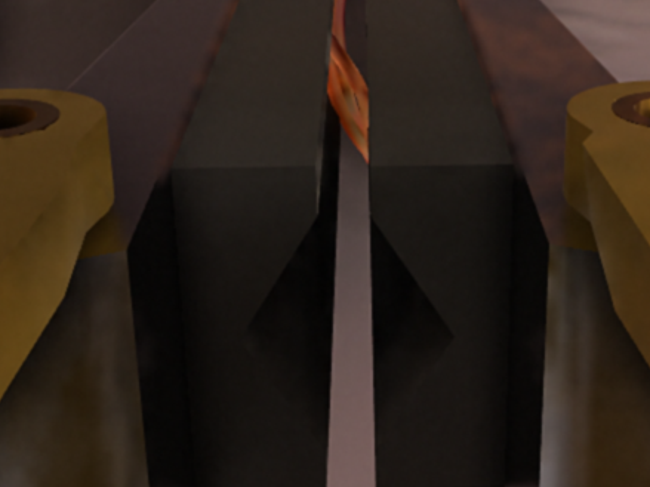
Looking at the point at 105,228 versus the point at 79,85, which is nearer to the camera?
the point at 105,228

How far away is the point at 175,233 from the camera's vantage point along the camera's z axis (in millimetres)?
68

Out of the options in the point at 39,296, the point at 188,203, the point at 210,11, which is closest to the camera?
the point at 39,296

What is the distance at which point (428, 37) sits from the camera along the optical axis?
0.303 feet

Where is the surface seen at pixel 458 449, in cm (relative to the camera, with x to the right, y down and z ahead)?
(0.8, 1.2, 7.3)

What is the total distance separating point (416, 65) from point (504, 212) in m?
0.021

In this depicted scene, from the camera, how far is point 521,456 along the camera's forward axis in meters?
0.065

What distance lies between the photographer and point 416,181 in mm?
67

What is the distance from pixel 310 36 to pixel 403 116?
2.1 centimetres

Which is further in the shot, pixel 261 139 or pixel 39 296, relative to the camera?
pixel 261 139

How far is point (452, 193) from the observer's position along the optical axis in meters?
0.067

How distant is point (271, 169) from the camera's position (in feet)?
0.219

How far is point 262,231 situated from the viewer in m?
0.068

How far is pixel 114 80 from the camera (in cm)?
8.0

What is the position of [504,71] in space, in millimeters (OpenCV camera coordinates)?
(11, -11, 80)

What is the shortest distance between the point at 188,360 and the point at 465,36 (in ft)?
0.115

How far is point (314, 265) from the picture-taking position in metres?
0.093

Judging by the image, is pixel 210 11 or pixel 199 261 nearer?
pixel 199 261

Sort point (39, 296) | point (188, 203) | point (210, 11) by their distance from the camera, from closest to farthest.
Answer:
point (39, 296), point (188, 203), point (210, 11)

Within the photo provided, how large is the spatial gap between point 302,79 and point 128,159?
20mm

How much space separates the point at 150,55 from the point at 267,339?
0.074 feet

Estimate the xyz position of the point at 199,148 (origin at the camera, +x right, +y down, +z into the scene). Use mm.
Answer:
(-7, -5, 70)

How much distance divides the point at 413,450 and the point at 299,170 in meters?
0.018
